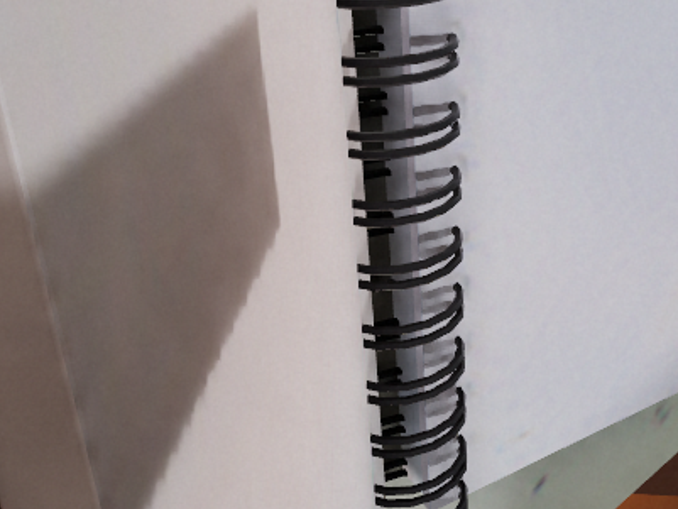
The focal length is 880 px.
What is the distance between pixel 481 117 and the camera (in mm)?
170

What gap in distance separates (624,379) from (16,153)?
0.20 m

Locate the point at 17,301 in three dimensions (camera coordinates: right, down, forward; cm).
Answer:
(-1.6, 0.2, 4.7)

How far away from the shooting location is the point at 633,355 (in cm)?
22.1

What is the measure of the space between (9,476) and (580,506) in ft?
0.78

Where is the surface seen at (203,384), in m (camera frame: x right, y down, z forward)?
(-0.010, 0.010, 0.072)

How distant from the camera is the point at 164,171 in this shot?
63mm

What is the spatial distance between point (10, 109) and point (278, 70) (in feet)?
0.19

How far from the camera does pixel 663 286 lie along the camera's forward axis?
0.22 meters

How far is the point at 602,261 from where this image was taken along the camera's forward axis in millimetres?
202

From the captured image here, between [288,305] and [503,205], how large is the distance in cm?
8.9

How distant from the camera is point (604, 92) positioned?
0.599 ft

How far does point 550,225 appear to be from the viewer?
0.19m

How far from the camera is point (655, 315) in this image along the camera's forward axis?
21.9cm

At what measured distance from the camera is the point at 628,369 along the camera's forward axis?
222 mm

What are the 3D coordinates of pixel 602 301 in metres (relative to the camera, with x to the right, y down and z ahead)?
(0.064, 0.012, 0.207)

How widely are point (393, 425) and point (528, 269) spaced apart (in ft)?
0.17

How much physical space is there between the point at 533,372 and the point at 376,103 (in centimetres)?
7.5
